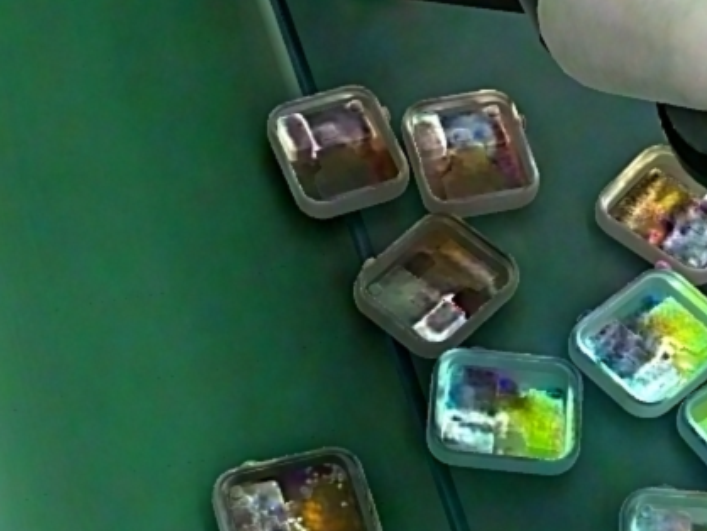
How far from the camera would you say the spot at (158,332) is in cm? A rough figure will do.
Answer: 60 cm
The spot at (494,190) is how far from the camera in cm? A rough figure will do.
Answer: 62 cm
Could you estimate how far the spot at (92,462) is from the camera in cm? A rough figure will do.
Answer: 57 cm
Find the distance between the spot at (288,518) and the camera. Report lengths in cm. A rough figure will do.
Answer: 55 cm
